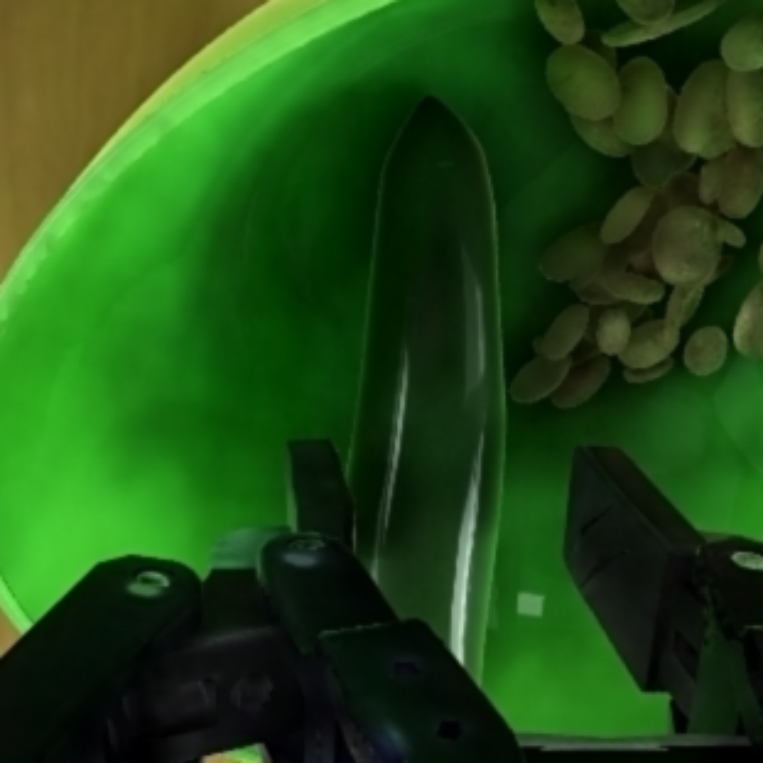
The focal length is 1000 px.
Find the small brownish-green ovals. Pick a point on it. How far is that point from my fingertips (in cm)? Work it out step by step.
Where the fingertips would meet: pixel (449, 490), depth ≈ 16.7 cm
Small brownish-green ovals: pixel (685, 249), depth ≈ 16.5 cm
Ahead = object depth - fingertip depth = 16.5 - 16.7 = -0.2 cm
Right of the fingertips ≈ 3.9 cm
Down from the fingertips ≈ -4.0 cm
Total distance = √(ahead² + right² + down²) = √((-0.2)² + 3.9² + (-4.0)²) = 5.6 cm
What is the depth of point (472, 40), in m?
0.152
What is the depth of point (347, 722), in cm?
8.8
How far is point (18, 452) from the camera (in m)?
0.134
